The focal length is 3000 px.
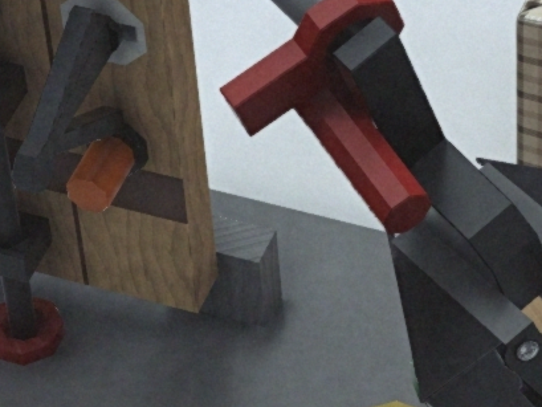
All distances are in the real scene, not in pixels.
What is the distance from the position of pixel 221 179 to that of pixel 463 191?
1.451 ft

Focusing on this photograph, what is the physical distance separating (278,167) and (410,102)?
449 mm

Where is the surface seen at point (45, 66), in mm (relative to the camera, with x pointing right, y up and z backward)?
(-61, 37, -811)

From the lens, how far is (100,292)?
895mm

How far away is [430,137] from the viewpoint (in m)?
0.503

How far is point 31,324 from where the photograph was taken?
87.8 cm

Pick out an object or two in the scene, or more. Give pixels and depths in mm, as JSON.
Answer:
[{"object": "orange handled peg", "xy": [98, 188], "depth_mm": 803}, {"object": "black angular latch", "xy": [72, 68], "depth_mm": 769}, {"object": "red ringed connector", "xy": [343, 125], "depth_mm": 486}]

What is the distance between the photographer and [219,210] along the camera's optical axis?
91.6 centimetres

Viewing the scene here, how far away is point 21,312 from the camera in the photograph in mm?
872

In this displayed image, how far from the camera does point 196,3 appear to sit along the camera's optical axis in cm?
99.7

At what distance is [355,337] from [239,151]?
0.317ft

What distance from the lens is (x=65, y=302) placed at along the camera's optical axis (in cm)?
89.3

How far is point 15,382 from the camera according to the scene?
873 millimetres

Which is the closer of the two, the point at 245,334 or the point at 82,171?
the point at 82,171

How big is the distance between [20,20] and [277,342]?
13.6cm

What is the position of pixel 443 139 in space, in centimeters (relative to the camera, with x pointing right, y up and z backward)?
(2.9, 1.1, -50.6)

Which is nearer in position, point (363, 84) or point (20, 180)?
point (363, 84)

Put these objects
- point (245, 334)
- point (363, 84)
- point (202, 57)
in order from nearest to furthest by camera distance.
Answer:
point (363, 84) → point (245, 334) → point (202, 57)
